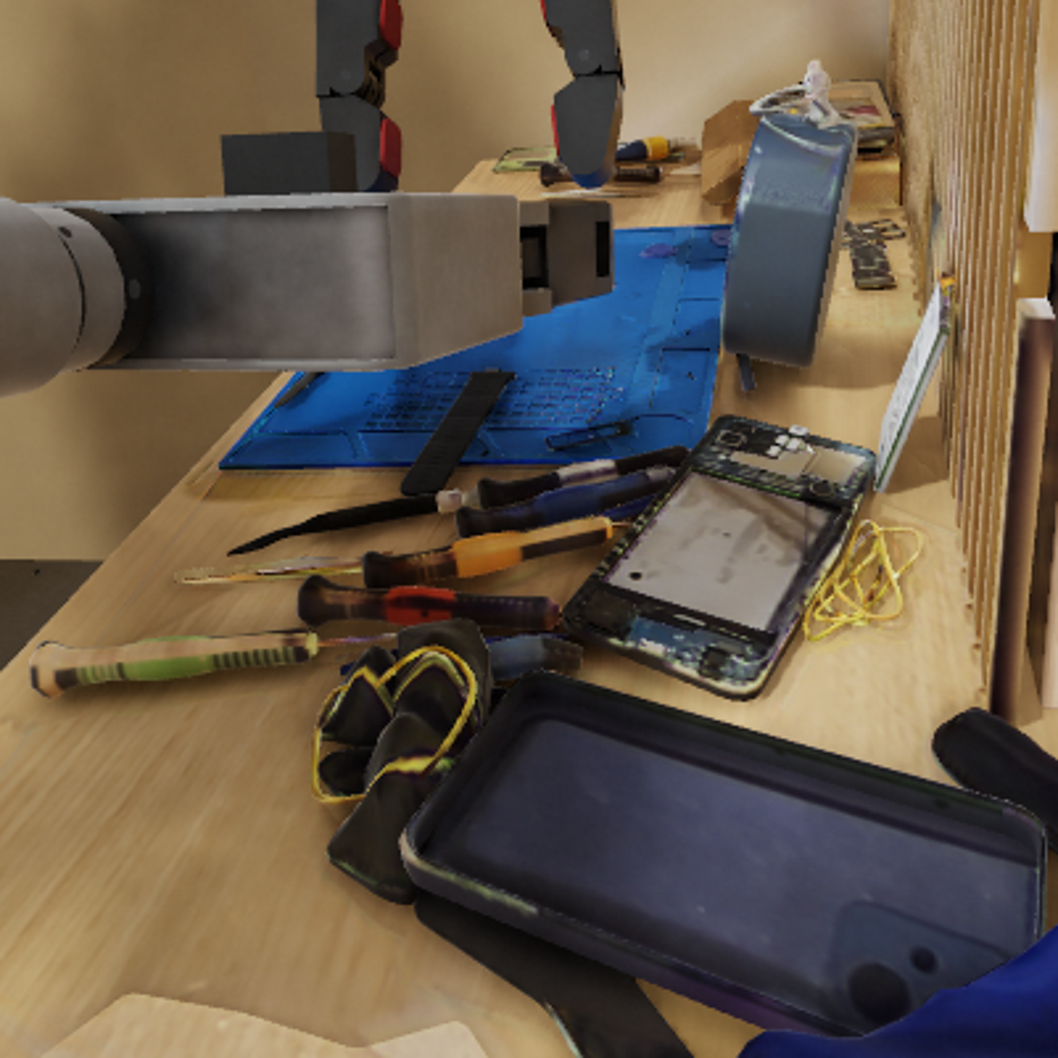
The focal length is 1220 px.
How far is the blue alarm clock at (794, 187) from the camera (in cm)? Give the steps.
Actual span ≈ 13.6 cm
Endpoints: (768, 361), (814, 60)
Span in pixels = sqrt((814 - 768)^2 + (361 - 60)^2) = 304 px
Distance from the camera = focal length * actual span / span in pixels = 1220 * 13.6 / 304 = 54.6 cm
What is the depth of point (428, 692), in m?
0.383
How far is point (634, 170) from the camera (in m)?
0.916
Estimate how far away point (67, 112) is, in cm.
120.4
